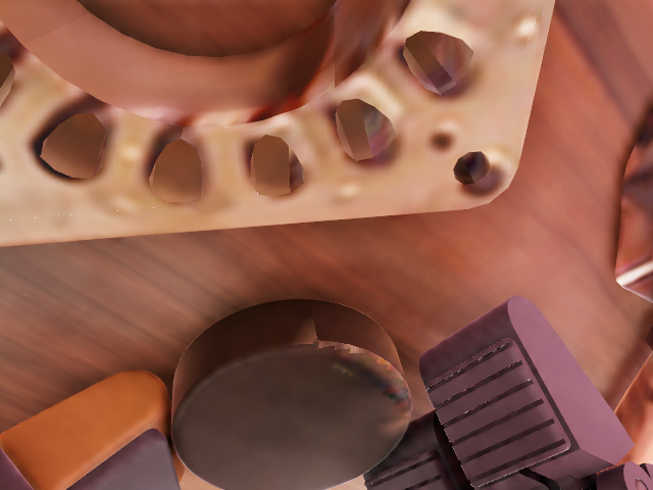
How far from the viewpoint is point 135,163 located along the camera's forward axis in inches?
2.88

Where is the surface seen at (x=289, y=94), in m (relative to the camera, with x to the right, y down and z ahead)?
(-0.004, -0.018, 0.075)

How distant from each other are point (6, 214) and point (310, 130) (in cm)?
3.8

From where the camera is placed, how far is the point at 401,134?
7.6cm

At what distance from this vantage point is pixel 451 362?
117 millimetres

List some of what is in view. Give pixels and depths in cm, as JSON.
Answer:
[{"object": "thick dark disc", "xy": [313, 368], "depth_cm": 11.2}]

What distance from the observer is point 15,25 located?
0.210 ft

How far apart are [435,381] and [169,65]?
2.86 inches

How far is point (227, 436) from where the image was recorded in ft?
0.392

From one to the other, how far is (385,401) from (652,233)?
61mm

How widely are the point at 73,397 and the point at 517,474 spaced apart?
82 mm

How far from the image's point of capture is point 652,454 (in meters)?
0.142

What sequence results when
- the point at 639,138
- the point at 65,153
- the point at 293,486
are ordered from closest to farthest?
the point at 65,153, the point at 639,138, the point at 293,486

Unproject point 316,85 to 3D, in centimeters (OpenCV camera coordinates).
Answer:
(-0.1, -1.9, 7.4)

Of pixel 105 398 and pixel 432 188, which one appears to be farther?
pixel 105 398

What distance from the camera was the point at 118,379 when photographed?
4.80 inches

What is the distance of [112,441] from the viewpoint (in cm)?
11.0

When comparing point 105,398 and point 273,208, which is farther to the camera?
point 105,398
